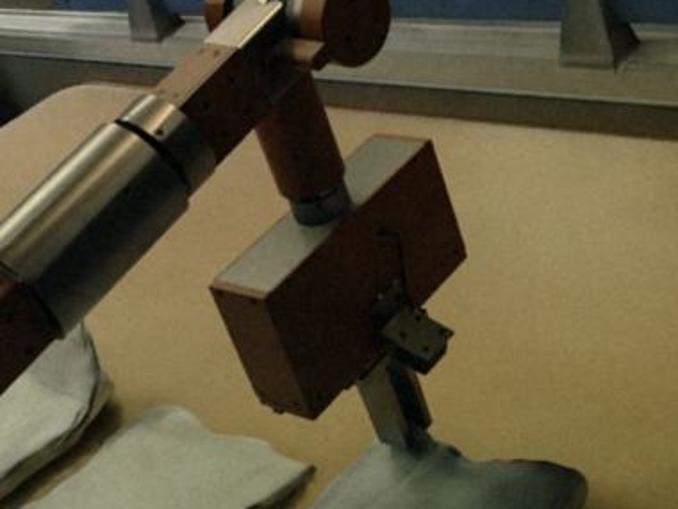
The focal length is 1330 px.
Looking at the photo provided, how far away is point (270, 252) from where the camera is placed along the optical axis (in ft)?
2.410

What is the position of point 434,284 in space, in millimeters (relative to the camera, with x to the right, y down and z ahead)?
(57, 18, 808)

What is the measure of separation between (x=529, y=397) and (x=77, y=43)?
3.077 feet

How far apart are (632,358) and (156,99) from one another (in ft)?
1.417

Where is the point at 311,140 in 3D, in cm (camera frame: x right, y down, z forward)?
(-1.5, -6.1, 71.2)

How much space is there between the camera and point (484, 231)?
43.03 inches

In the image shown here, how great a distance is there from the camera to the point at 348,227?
741 millimetres

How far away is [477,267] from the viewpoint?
1.050 metres

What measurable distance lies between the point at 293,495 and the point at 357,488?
0.211 ft

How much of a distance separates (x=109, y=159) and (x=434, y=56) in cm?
73.5

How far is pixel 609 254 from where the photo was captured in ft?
3.334

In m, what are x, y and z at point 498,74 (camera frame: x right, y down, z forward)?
(0.145, -0.165, 1.223)

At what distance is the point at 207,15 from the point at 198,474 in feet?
1.152

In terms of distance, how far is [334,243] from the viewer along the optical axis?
2.409 ft

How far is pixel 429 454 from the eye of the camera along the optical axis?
82.6 centimetres

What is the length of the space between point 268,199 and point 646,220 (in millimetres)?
365

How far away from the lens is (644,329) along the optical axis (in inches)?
36.52

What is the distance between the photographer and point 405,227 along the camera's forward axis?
0.779 metres
